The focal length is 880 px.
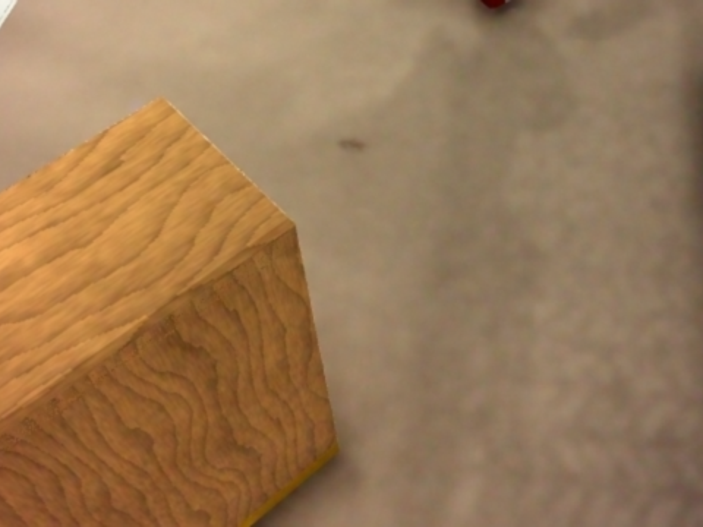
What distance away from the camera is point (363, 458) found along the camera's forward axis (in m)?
0.309

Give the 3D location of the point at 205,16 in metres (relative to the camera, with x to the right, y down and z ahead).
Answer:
(-0.072, -0.123, 0.440)

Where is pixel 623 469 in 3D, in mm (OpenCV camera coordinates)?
(94, 72, 301)

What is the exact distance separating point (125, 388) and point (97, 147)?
0.189ft

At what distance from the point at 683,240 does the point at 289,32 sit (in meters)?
0.211

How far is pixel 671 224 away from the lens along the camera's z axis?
355 millimetres

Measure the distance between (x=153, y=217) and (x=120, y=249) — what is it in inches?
0.40

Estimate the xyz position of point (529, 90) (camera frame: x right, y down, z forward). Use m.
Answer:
(0.082, -0.080, 0.401)

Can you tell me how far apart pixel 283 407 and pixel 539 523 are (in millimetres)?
102

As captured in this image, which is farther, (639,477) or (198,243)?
(639,477)

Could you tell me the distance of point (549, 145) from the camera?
1.253 ft

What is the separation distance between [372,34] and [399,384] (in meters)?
0.187

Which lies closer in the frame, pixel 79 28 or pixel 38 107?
pixel 38 107

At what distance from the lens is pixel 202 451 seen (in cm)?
23.7

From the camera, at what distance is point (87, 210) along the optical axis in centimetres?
19.8

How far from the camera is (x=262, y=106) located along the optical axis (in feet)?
1.327

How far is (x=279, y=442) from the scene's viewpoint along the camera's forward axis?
10.58 inches

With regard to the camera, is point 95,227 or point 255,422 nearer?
point 95,227

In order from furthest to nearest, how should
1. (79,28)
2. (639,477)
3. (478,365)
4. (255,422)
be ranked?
1. (79,28)
2. (478,365)
3. (639,477)
4. (255,422)

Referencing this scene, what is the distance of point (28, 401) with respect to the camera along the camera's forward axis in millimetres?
174

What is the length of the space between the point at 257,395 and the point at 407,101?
20.3 cm

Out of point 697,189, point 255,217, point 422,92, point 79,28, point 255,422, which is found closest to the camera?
point 255,217

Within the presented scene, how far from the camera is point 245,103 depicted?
0.406m
